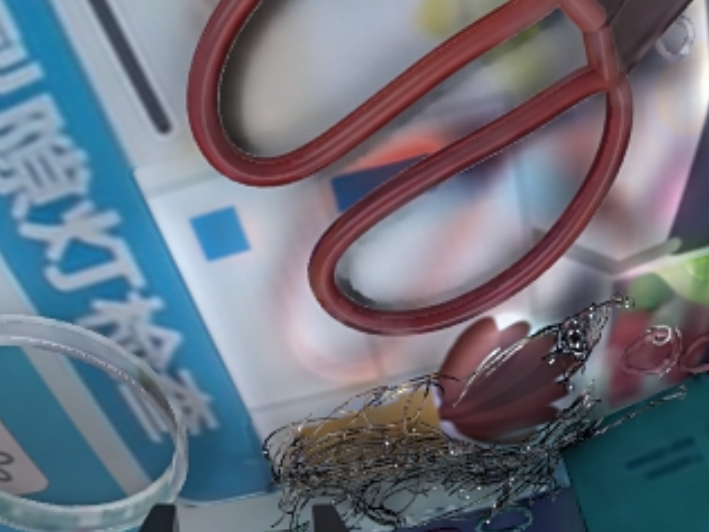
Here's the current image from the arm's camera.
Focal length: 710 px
depth at the clear plastic ring at (x=86, y=402): 0.183m
spatial distance the spot at (x=472, y=88) to the clear plastic ring at (x=86, y=402): 0.129m
3D distance between the spot at (x=212, y=301) and the spot at (x=162, y=52): 0.064m
depth at the spot at (x=232, y=88): 0.142m
the spot at (x=155, y=176) observed depth: 0.151m
